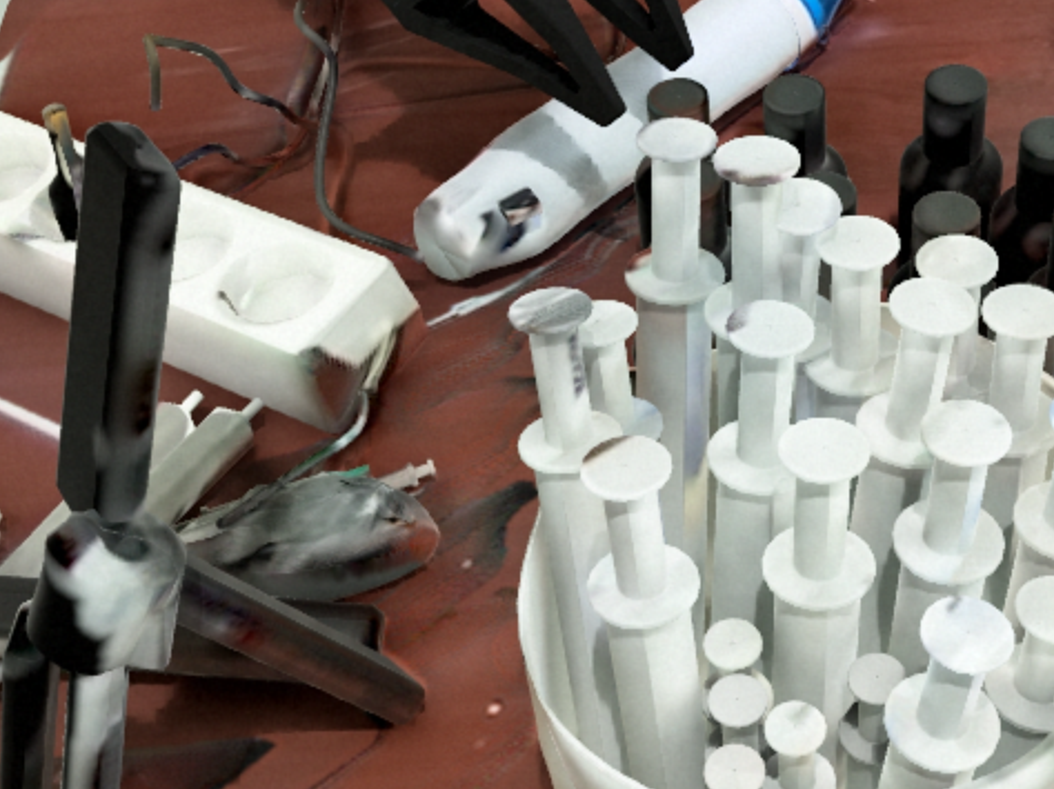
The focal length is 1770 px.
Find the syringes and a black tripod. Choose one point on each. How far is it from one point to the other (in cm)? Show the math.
Syringes: pixel (846, 612), depth ≈ 39.6 cm
Black tripod: pixel (136, 563), depth ≈ 39.8 cm
Offset in the image plane ≈ 15.9 cm
Depth offset = 39.8 - 39.6 = 0.2 cm
Distance = sqrt(offset in the image plane^2 + depth offset^2) = sqrt(15.9^2 + 0.2^2) = 15.9 cm
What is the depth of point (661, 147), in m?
0.42
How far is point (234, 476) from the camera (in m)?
0.60
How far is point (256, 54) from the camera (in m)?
0.76
